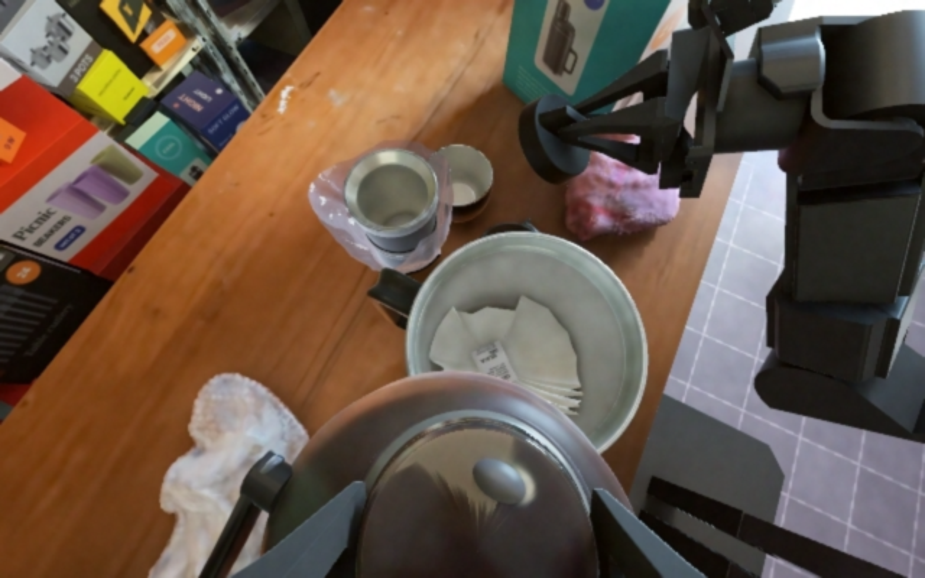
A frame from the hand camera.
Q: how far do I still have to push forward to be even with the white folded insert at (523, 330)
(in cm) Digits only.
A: 25.0
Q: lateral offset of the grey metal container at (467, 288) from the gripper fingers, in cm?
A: left by 0.9
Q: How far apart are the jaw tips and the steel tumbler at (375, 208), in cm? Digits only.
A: 27.4
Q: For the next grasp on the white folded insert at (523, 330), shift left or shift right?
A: right
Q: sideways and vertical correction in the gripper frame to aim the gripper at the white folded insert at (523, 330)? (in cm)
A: right by 4.3; down by 5.0
